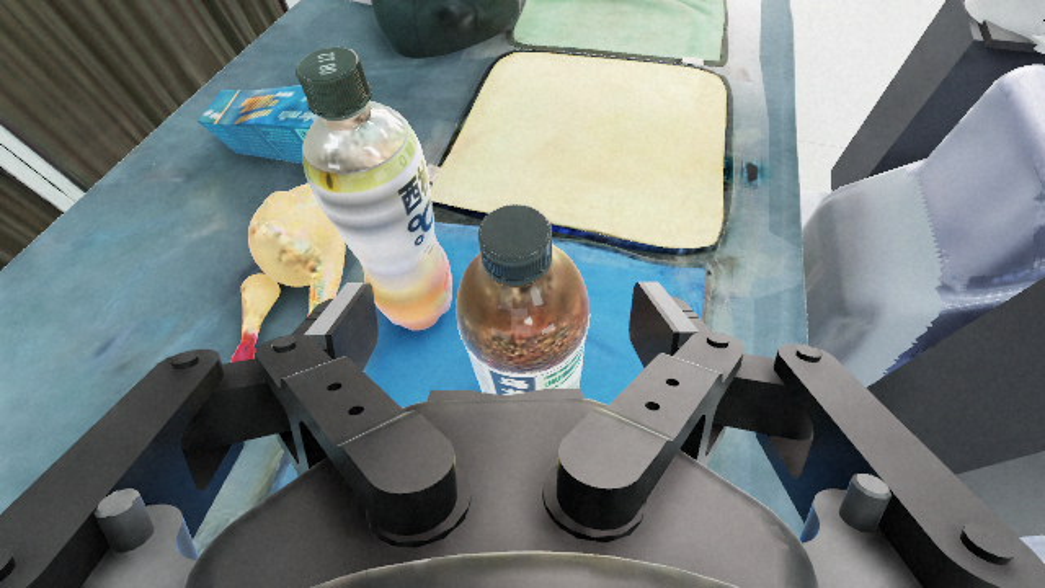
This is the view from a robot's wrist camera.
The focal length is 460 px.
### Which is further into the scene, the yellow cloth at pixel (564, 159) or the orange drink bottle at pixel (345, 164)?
The yellow cloth.

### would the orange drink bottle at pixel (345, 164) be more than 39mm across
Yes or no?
Yes.

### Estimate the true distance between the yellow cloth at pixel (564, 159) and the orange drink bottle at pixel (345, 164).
289mm.

